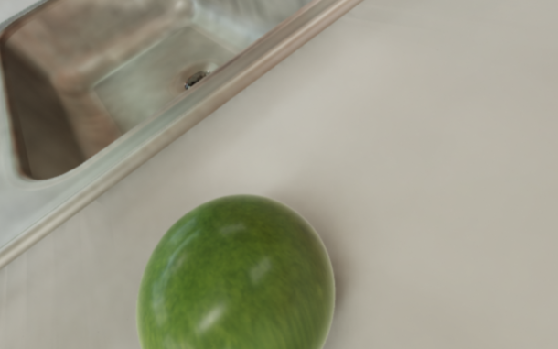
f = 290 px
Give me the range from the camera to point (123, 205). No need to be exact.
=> approximately 7 inches
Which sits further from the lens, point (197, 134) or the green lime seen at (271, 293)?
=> point (197, 134)
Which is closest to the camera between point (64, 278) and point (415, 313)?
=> point (415, 313)
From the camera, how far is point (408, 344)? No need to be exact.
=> approximately 4 inches
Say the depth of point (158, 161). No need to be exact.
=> approximately 7 inches
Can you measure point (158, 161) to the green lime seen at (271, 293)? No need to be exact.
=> approximately 6 inches
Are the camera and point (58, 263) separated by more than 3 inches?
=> yes
